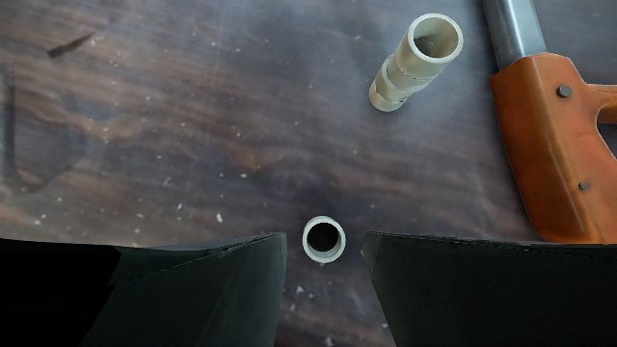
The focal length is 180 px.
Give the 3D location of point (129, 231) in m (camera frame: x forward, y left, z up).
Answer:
(0.102, 0.098, -0.032)

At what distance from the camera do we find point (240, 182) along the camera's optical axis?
104 mm

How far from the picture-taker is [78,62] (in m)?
0.113

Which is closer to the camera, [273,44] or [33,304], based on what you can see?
[33,304]

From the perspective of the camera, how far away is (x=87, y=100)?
0.361ft

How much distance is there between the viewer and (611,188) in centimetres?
8.2

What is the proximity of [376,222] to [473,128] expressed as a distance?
7.9cm

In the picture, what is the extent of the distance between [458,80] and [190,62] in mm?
163

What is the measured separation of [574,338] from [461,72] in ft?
0.449

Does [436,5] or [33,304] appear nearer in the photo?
[33,304]

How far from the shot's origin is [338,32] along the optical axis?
115 millimetres

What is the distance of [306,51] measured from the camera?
0.113m

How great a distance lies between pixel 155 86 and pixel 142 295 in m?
0.140

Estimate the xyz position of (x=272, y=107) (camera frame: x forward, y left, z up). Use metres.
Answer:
(0.109, 0.021, 0.039)

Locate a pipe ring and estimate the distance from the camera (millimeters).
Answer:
(321, 254), 94 millimeters

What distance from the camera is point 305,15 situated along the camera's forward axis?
0.116 meters

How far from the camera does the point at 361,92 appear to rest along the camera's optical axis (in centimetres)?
11.0

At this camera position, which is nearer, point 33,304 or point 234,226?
point 33,304
